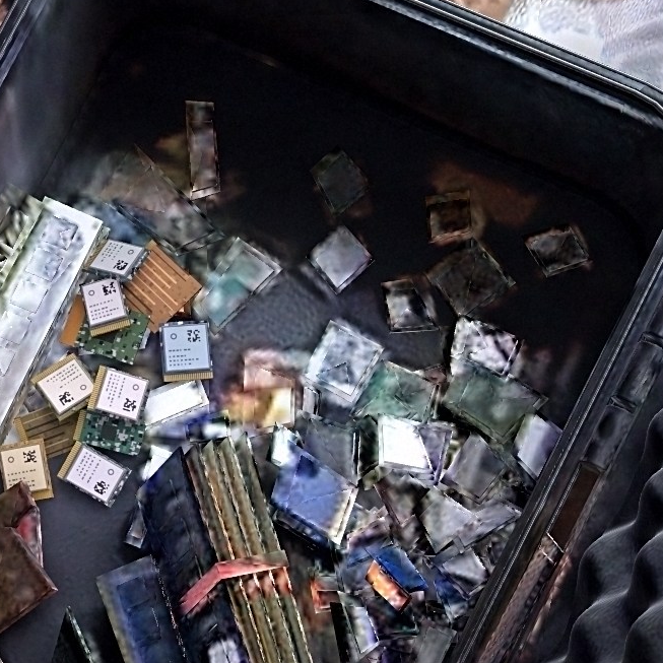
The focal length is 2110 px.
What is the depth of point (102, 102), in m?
0.88
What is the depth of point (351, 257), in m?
0.84
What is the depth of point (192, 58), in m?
0.87
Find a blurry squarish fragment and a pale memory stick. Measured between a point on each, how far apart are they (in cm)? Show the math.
Blurry squarish fragment: pixel (261, 411), depth: about 83.7 cm
Pale memory stick: pixel (8, 278), depth: about 85.3 cm
Offset across the image: about 11.5 cm
Depth offset = 85.3 - 83.7 = 1.6 cm
Straight-line distance = sqrt(offset across the image^2 + depth offset^2) = sqrt(11.5^2 + 1.6^2) = 11.6 cm
